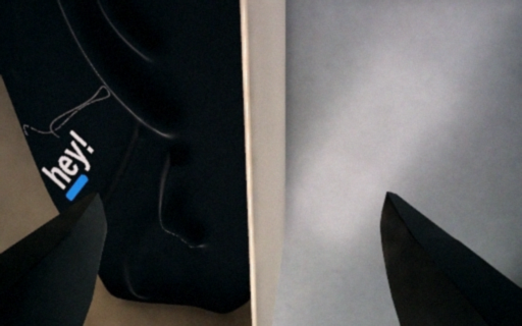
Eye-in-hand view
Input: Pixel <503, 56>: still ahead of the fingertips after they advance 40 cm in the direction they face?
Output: No.
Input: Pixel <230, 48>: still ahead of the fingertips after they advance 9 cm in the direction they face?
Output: Yes.
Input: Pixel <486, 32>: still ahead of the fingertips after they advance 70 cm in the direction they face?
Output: No.
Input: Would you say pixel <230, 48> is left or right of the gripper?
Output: Left.
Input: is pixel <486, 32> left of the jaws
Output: No.
